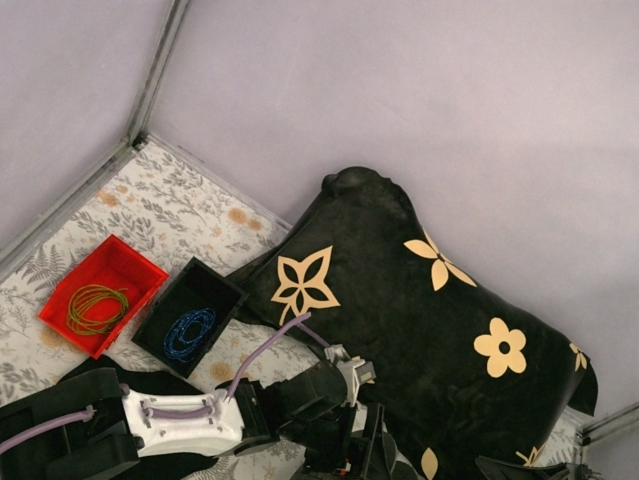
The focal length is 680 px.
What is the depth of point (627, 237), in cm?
119.8
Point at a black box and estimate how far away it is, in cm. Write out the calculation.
Location: (188, 284)
Opposite edges: (158, 360), (218, 273)
Span in the image = sqrt((218 - 158)**2 + (360 - 273)**2) = 106 px
True span ~ 18.2 cm
Depth = focal length * true span / span in the image = 680 * 18.2 / 106 = 116.8 cm
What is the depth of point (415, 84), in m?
1.16
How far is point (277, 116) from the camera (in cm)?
131.1
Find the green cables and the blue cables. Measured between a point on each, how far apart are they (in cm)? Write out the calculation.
Green cables: pixel (124, 302), depth ~ 117.3 cm
Blue cables: pixel (195, 340), depth ~ 118.9 cm
Offset across the image ~ 13.7 cm
Depth offset = 118.9 - 117.3 = 1.6 cm
Distance = sqrt(offset across the image**2 + depth offset**2) = sqrt(13.7**2 + 1.6**2) = 13.8 cm
